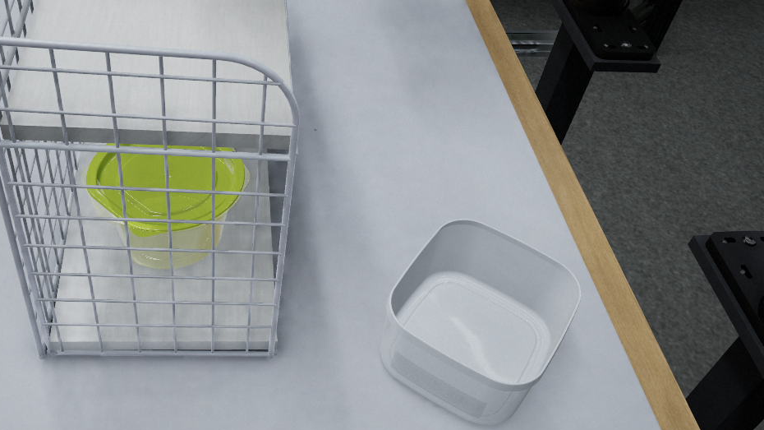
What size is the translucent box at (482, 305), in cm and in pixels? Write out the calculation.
Physical size ≈ 13.6 cm
Edge pixels: (428, 399), (520, 240)
Apparent size = sqrt((520 - 428)^2 + (399 - 240)^2) = 184 px
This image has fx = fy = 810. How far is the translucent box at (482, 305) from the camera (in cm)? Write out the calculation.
Depth = focal length * physical size / apparent size = 810 * 13.6 / 184 = 59.9 cm
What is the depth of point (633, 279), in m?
1.549
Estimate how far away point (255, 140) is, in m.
0.418
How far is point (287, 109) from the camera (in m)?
0.432
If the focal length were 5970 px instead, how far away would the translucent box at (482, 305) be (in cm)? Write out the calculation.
Depth = focal length * physical size / apparent size = 5970 * 13.6 / 184 = 441.3 cm
